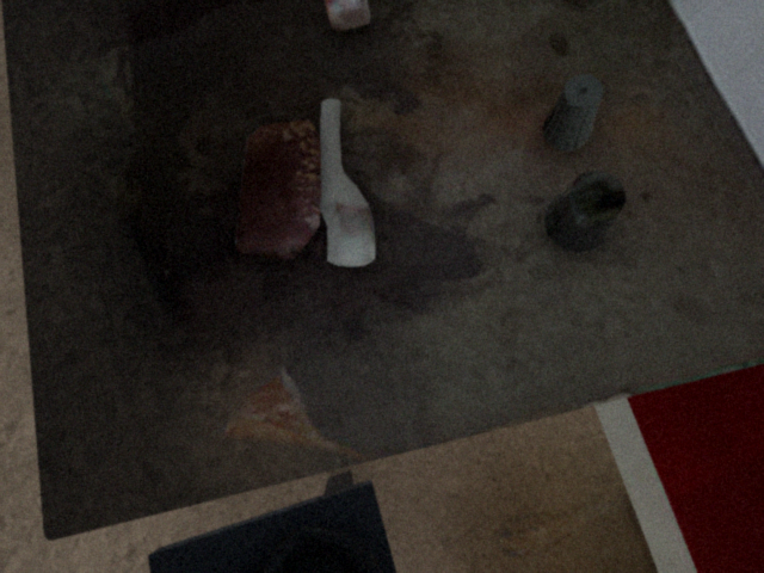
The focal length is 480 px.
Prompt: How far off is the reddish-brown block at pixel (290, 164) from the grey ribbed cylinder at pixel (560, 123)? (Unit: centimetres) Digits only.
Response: 19.4

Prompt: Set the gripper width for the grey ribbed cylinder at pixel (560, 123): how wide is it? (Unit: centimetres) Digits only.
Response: 2.9

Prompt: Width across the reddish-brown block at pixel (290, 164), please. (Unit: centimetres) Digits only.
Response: 6.1

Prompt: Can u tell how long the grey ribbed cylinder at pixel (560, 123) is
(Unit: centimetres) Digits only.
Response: 5.3

